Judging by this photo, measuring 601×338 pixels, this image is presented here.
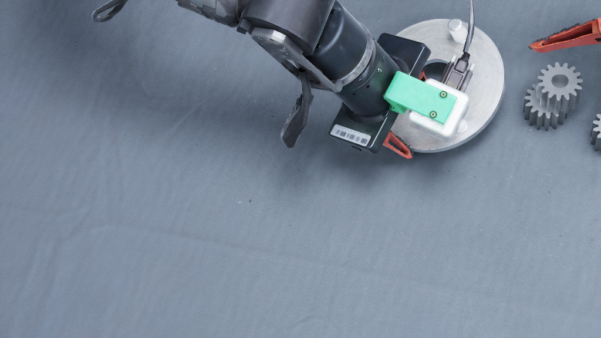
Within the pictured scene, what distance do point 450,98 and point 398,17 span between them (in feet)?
0.792

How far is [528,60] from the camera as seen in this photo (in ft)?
3.769

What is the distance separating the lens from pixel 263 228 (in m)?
1.095

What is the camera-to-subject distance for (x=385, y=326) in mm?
1032

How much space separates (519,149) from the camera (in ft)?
3.615

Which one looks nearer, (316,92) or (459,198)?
(459,198)

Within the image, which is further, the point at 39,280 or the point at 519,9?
the point at 519,9

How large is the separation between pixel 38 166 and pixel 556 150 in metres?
0.509

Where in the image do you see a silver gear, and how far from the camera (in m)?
[554,92], 1.068 m

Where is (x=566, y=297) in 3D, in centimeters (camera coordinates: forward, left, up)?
(102.5, -23.6, -11.3)

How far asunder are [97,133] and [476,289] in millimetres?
412

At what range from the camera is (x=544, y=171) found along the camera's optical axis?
1087 mm

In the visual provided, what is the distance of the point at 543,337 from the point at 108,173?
44.8 cm

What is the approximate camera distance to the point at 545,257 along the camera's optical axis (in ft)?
3.430

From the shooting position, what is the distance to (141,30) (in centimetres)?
122.7

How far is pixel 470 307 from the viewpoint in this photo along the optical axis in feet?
3.383

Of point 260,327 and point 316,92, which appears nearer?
point 260,327

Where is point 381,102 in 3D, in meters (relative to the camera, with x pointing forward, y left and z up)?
(0.998, -0.070, 0.057)
